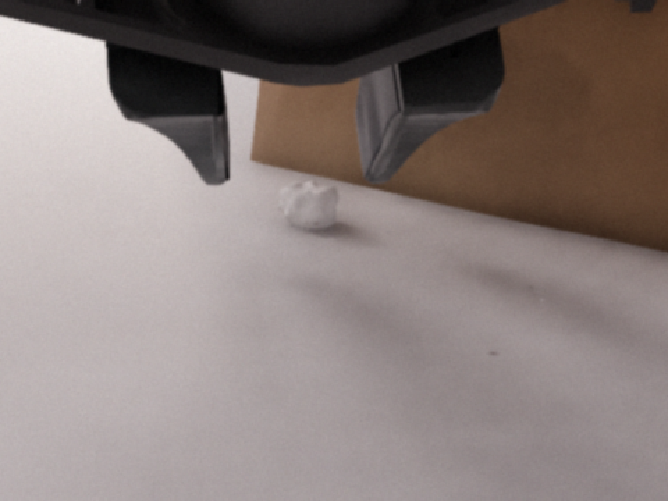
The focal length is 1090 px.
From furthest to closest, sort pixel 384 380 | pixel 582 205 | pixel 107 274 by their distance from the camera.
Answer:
pixel 582 205
pixel 107 274
pixel 384 380

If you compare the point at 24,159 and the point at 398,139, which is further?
the point at 24,159

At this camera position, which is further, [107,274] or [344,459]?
[107,274]

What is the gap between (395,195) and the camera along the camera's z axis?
0.358 m

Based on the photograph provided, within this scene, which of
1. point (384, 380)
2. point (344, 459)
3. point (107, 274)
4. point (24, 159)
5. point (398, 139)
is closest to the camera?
point (344, 459)

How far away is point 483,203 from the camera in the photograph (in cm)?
33.4

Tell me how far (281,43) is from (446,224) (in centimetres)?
12.2

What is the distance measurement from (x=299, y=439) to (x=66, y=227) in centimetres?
15.7

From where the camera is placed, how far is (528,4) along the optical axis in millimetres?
227

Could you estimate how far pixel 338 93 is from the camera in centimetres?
37.2

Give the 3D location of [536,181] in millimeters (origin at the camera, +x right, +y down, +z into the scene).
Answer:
(60, -20, 319)

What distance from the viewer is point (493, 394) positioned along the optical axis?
0.216 meters

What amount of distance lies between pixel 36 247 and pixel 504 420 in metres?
0.164

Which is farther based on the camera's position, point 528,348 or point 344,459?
point 528,348

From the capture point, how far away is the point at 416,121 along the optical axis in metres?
0.258

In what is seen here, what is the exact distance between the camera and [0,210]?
352 mm

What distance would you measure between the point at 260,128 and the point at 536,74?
0.125m

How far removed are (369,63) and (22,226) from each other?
156mm

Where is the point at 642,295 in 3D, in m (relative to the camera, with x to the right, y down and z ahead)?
(0.076, 0.011, 0.265)

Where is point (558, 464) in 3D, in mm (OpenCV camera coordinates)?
(39, 37, 189)

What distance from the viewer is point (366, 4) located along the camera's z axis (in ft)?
0.685

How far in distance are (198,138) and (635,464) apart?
0.435 feet

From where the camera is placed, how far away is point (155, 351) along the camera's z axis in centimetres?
24.1
